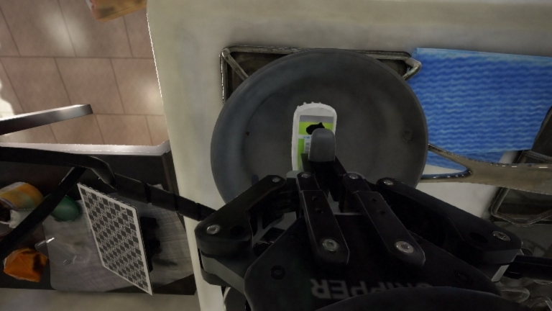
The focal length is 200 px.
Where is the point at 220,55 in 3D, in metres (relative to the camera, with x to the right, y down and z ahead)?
(-0.065, -0.115, 0.235)

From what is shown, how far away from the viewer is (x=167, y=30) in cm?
21.7

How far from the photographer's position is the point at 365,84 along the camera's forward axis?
0.632ft

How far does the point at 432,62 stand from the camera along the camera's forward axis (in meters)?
0.223

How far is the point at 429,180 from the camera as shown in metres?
0.202

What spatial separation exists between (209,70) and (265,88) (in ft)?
0.301

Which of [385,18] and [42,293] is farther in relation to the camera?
[42,293]

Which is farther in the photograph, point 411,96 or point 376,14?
point 376,14

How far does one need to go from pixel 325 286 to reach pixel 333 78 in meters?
0.181

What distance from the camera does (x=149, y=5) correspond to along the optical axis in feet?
0.685

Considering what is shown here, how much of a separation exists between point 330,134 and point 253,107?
0.324ft

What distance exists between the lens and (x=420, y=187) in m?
0.299

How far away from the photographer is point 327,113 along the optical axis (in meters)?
0.171

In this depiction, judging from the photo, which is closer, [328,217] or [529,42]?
[328,217]

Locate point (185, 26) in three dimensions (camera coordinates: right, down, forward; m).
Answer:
(-0.097, -0.138, 0.218)

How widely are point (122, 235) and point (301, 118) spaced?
1.870ft

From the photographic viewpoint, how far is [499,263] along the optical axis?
80 mm
